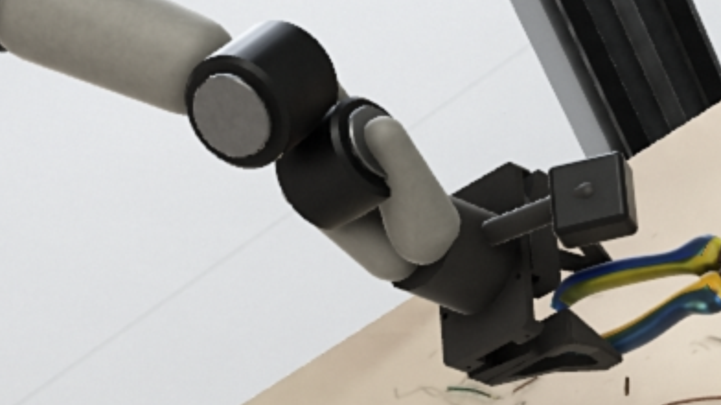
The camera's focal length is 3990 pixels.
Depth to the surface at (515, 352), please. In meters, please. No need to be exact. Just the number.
2.2
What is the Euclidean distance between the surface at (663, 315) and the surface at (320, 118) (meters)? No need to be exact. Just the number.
0.2
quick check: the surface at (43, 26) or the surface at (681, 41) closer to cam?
surface at (43, 26)
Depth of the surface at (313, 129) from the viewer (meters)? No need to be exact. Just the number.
2.1
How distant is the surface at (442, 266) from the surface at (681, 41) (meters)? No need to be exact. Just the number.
0.8
